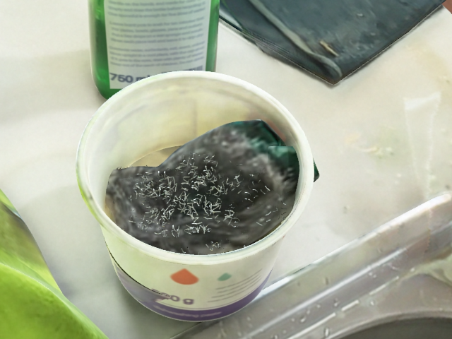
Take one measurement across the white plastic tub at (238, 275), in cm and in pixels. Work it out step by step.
Physical size: about 12.5 cm
Edge pixels: (129, 293), (241, 79)
Size in pixels = sqrt((241 - 129)^2 + (293 - 79)^2) = 242 px
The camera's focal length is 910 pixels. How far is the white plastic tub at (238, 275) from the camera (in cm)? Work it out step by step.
Distance from the camera = focal length * physical size / size in pixels = 910 * 12.5 / 242 = 47.0 cm
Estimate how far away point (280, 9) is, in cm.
61.4
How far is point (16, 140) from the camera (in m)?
0.55
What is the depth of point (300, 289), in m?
0.50
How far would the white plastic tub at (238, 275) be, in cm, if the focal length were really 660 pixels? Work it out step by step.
Distance from the camera = focal length * physical size / size in pixels = 660 * 12.5 / 242 = 34.1 cm
